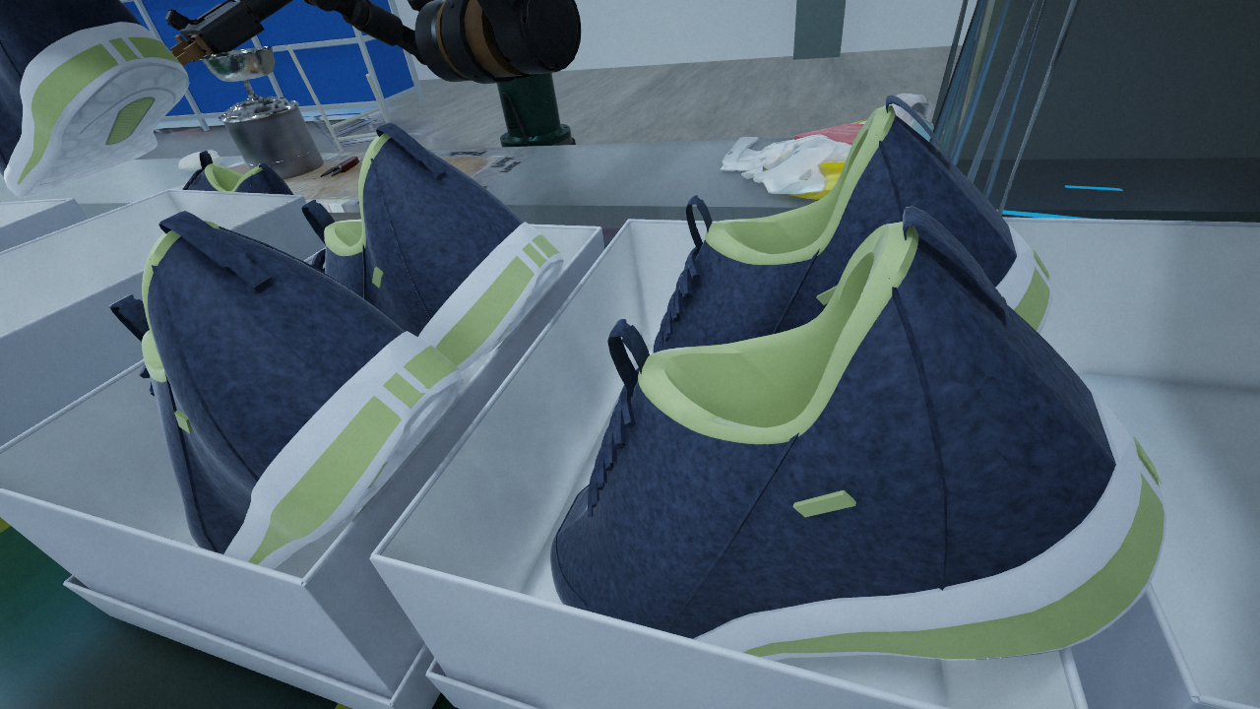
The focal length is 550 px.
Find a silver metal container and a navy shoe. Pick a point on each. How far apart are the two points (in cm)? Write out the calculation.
Silver metal container: pixel (277, 144), depth ≈ 94.3 cm
Navy shoe: pixel (286, 364), depth ≈ 19.5 cm
Offset across the image ≈ 60.6 cm
Depth offset = 94.3 - 19.5 = 74.8 cm
Straight-line distance = √(offset across the image² + depth offset²) = √(60.6² + 74.8²) = 96.3 cm
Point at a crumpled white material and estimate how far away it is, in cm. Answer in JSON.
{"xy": [791, 169], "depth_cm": 67.9}
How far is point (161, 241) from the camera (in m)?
0.191
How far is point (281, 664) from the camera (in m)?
0.260
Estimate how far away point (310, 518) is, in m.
0.210
